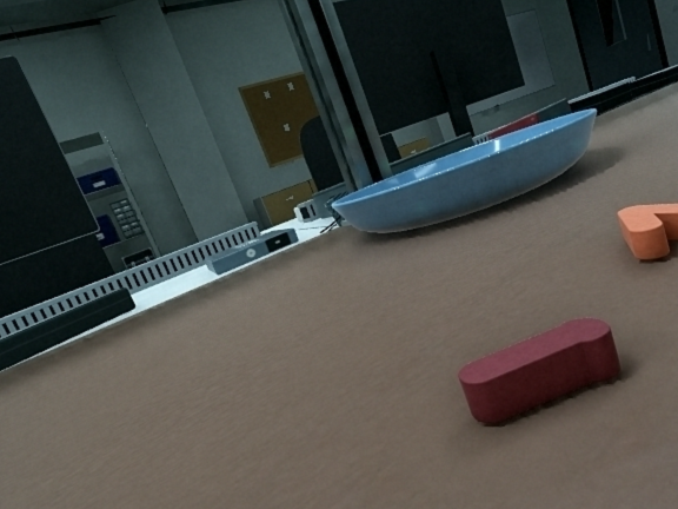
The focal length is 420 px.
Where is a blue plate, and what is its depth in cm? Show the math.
Position in the image: (386, 200)
Endpoints: (350, 223), (590, 136)
Span in the image = √((590 - 350)² + (223 - 136)²) = 255 px
Actual span ≈ 15.8 cm
Depth = focal length · actual span / span in the image = 420 · 15.8 / 255 = 26.0 cm
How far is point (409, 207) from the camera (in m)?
0.252
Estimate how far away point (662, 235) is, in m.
0.108
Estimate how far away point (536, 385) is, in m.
0.072
